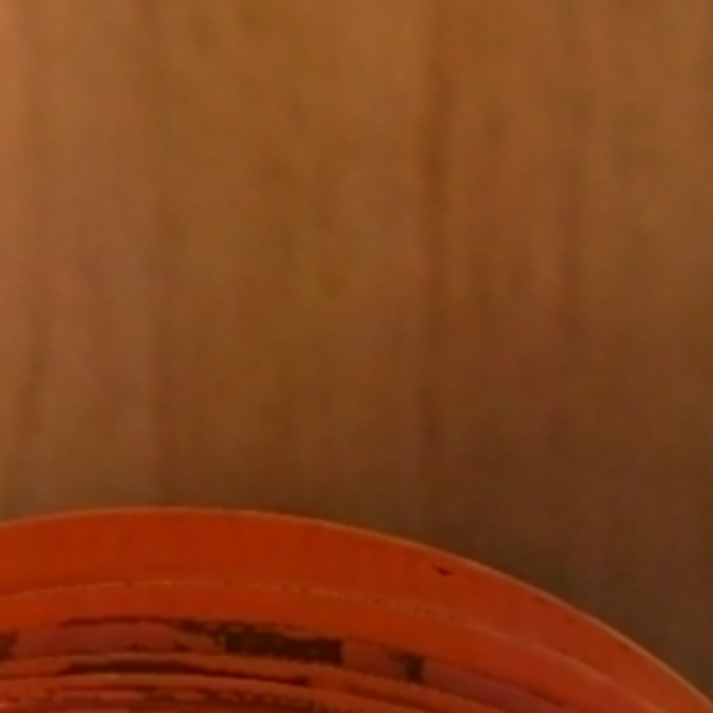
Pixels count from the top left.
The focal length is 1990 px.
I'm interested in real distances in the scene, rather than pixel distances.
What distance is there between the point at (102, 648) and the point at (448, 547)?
That's roughly 52 mm.
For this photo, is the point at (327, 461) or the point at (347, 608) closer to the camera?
The point at (347, 608) is closest.
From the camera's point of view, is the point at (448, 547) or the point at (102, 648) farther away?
The farther one is the point at (448, 547).
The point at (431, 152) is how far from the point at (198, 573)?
Best guess: 41 mm.
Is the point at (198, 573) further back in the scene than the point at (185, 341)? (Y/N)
N
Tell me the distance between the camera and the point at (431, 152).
111 mm or so.
